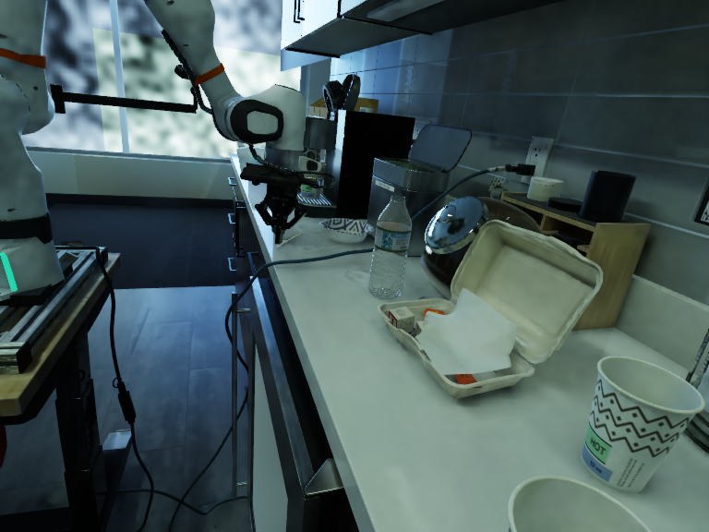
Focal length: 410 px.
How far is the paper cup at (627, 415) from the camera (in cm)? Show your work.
Real size ≈ 13.5 cm
Endpoints: (586, 470), (664, 368)
Apparent size = √((664 − 586)² + (470 − 368)²) = 128 px
Distance from the camera = focal length × real size / apparent size = 410 × 13.5 / 128 = 43.2 cm
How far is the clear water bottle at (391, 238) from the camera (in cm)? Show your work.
Real size ≈ 19.6 cm
Endpoints: (383, 299), (398, 194)
Apparent size = √((398 − 383)² + (299 − 194)²) = 106 px
Distance from the camera = focal length × real size / apparent size = 410 × 19.6 / 106 = 75.8 cm
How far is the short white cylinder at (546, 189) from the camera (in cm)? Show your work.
Real size ≈ 6.2 cm
Endpoints: (530, 186), (560, 193)
Apparent size = √((560 − 530)² + (193 − 186)²) = 31 px
Distance from the camera = focal length × real size / apparent size = 410 × 6.2 / 31 = 82.0 cm
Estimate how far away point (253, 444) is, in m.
1.04
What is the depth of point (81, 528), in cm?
102.9
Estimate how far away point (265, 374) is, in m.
0.72
